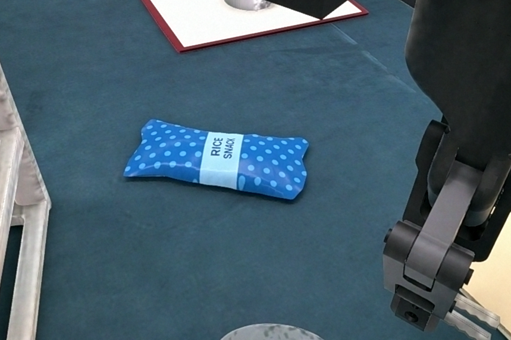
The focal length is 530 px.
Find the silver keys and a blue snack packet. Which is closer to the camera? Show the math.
Silver keys: at (494, 318), depth ≈ 25.0 cm
Blue snack packet: at (256, 153), depth ≈ 37.9 cm
Compare the depths: 25.0 < 37.9
Answer: silver keys
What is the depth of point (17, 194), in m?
0.332
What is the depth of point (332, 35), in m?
0.551
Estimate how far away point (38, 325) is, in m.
0.288
